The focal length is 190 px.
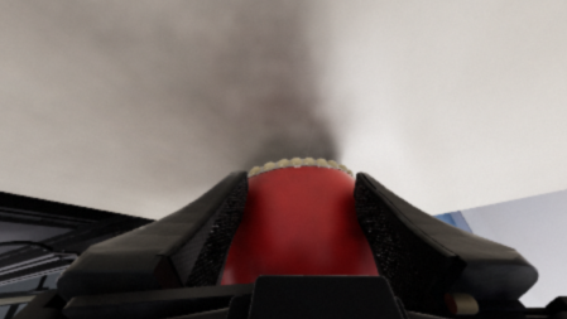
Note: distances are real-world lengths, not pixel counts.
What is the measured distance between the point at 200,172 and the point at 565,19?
0.25m

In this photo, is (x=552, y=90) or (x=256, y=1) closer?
(x=256, y=1)

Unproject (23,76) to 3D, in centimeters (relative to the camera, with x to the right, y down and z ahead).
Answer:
(-11.5, -3.7, 9.1)

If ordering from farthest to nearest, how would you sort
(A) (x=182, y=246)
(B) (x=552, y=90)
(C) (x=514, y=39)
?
(B) (x=552, y=90)
(C) (x=514, y=39)
(A) (x=182, y=246)

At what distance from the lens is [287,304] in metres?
0.03

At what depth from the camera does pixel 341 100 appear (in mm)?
116

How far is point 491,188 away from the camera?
0.32 meters

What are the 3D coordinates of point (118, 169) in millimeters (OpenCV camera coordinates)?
(-132, 8, 161)

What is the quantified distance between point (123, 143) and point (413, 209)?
175mm

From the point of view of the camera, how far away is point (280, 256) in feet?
0.31

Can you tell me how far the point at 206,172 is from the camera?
0.580 ft

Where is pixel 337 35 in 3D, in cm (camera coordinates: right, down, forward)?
(2.5, -5.6, 8.3)

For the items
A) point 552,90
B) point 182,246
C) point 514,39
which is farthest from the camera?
point 552,90

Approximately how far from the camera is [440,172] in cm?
23.1

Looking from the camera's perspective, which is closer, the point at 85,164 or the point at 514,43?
the point at 514,43

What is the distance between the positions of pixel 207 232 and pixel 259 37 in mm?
84

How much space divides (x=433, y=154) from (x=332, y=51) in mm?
174

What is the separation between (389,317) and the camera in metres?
0.03

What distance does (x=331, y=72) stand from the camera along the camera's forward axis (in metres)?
0.10

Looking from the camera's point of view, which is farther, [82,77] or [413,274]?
[82,77]

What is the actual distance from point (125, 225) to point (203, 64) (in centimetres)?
28.1

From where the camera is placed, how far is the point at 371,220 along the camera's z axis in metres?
0.09

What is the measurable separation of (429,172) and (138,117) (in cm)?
29.7
